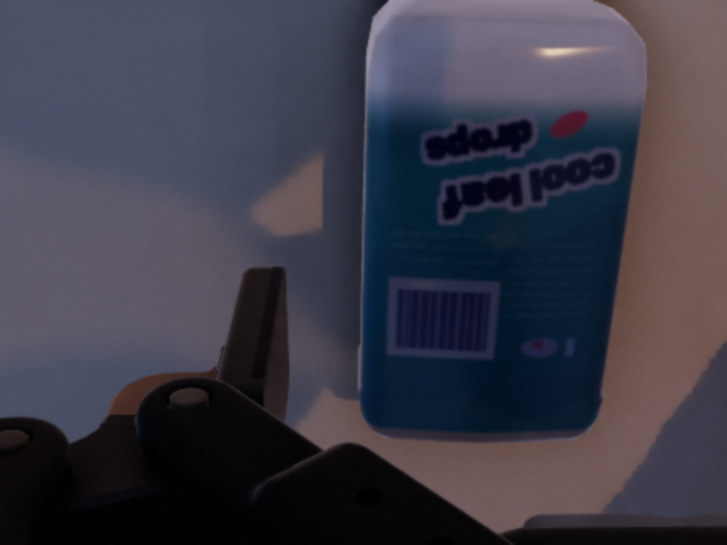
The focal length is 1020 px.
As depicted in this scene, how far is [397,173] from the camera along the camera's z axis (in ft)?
0.700

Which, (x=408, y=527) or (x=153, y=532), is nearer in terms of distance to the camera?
(x=408, y=527)

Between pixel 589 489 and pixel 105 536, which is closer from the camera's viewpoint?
pixel 105 536

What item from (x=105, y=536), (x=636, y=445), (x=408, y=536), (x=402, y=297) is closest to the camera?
(x=408, y=536)

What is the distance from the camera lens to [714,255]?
0.849 feet

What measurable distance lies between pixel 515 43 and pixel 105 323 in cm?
13.1

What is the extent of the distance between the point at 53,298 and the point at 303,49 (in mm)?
92

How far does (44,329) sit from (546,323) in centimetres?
13.0

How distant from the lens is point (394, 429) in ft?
0.793

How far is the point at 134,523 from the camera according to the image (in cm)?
11.0

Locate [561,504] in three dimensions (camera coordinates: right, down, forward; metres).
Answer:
(0.057, 0.067, 0.293)

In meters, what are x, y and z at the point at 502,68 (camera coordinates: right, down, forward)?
(0.028, -0.041, 0.203)

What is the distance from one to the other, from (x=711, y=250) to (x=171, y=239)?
13.7cm

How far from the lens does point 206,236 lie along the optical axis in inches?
10.06

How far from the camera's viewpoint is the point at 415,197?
8.48 inches

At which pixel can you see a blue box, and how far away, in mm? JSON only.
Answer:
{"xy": [447, 309], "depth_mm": 226}

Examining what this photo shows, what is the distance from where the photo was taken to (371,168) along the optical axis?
215 mm

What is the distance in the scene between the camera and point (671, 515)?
0.295 m
